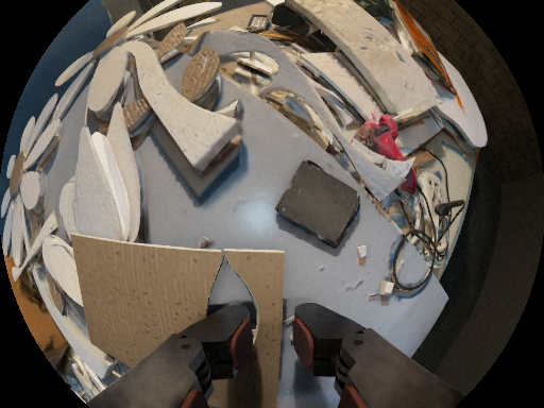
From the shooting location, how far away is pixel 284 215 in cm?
17.4

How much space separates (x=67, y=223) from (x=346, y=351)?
31.7cm

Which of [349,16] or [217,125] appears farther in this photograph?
[349,16]

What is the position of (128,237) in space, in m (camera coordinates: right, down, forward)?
(-0.143, 0.033, 0.147)

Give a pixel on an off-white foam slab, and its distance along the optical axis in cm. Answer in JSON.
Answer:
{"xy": [367, 45], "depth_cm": 22.3}

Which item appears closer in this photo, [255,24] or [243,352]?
[243,352]

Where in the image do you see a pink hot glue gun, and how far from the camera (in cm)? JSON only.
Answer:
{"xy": [381, 143], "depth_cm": 21.0}

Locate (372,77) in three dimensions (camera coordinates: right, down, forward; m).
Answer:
(0.159, -0.202, 0.222)

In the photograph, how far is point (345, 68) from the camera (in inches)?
9.93

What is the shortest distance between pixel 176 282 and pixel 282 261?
8.8cm

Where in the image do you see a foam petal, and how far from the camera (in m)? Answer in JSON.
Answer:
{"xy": [97, 213], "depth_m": 0.131}

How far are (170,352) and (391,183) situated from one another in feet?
0.75

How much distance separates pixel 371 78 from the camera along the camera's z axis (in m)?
0.23

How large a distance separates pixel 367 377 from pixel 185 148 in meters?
0.21

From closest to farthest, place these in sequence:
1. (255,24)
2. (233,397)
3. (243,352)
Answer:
(243,352) < (233,397) < (255,24)

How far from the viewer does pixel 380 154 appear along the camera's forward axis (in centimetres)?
20.4

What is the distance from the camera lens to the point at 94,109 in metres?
0.16

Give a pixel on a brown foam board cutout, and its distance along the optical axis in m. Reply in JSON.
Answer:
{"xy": [132, 283], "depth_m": 0.125}

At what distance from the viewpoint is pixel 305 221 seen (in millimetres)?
174

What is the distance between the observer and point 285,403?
0.451ft

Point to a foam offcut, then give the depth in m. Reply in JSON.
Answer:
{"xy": [378, 180], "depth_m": 0.180}

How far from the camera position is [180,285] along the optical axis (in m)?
0.13
